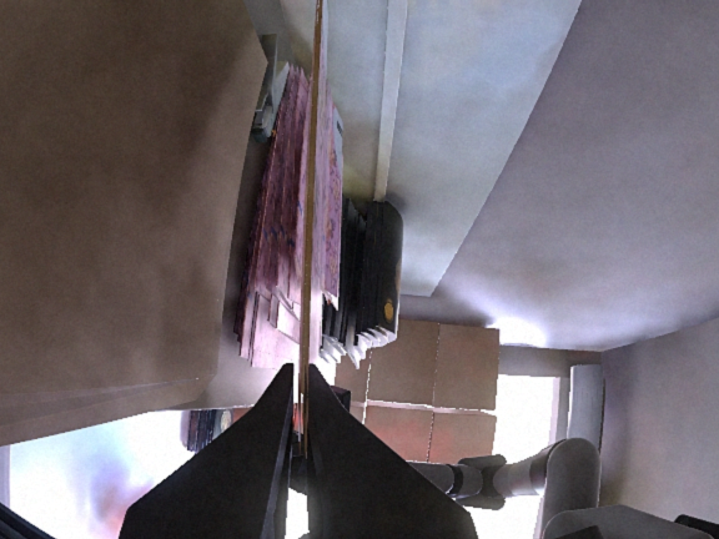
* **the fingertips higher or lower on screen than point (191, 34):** lower
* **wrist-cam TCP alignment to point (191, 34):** left 88 mm / up 150 mm
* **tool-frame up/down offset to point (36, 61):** up 121 mm
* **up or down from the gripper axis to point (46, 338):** down
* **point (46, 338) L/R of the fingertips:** left
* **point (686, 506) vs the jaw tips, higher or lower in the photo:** lower
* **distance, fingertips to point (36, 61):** 183 mm
